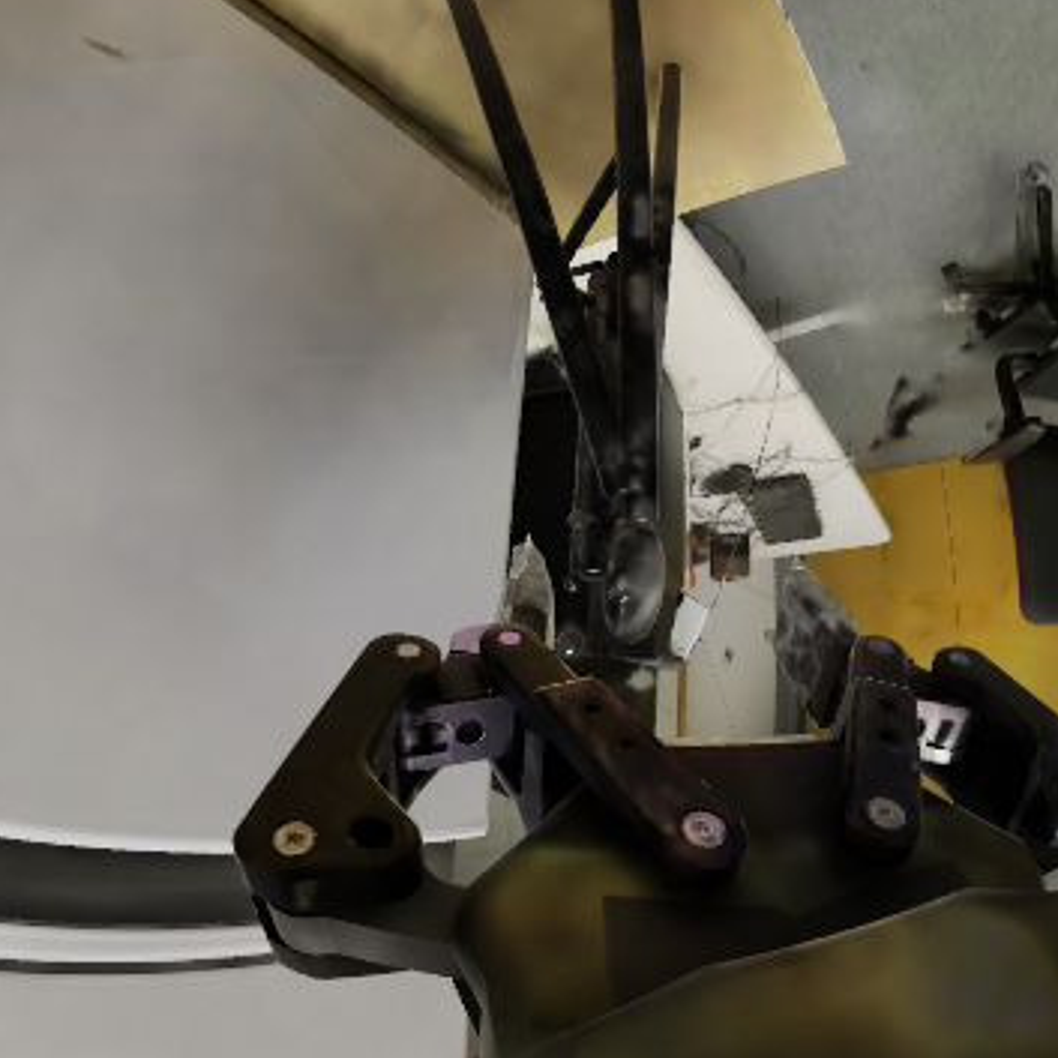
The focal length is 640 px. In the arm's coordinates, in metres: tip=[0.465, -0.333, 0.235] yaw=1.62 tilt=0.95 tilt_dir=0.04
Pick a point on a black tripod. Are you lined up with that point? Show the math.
Black tripod: pixel (612, 376)
Going straight down, the gripper lands at: (651, 69)
Gap right in the picture ≈ -0.017 m
Gap up in the picture ≈ 0.005 m, ignoring height (the point only appears below the landing spot because of the viewpoint)
Picture right, in the arm's axes = (cos(yaw), sin(yaw)) = (cos(1.62), sin(1.62)) = (-0.049, 0.999)
Picture up, in the arm's axes = (-sin(yaw), cos(yaw)) = (-0.999, -0.049)
Move = gap right * picture right + gap up * picture up = -0.017 * (-0.049, 0.999) + 0.005 * (-0.999, -0.049) = (-0.004, -0.017) m
Target = tip + move = (0.465, -0.333) + (-0.004, -0.017) = (0.461, -0.350) m
Length of the move = sqrt((-0.004)^2 + (-0.017)^2) = 0.017 m
Lined up (within 0.02 m)? 0.017 < 0.02, so yes
